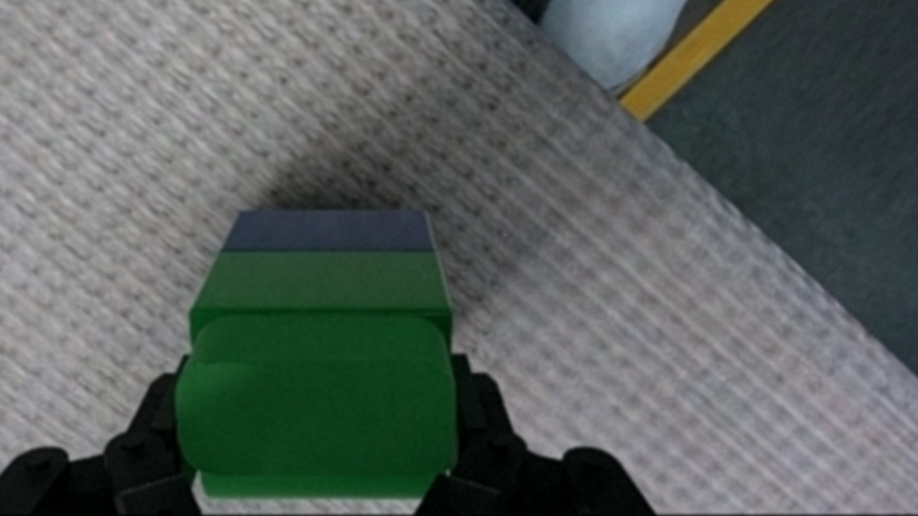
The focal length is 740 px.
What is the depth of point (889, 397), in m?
0.279
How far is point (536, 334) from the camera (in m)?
0.275
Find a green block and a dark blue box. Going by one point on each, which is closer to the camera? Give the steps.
Green block: pixel (288, 415), depth: about 15.8 cm
Dark blue box: pixel (359, 236), depth: about 22.2 cm
Comparison: 15.8 < 22.2
Closer: green block
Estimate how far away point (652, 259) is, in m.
0.266
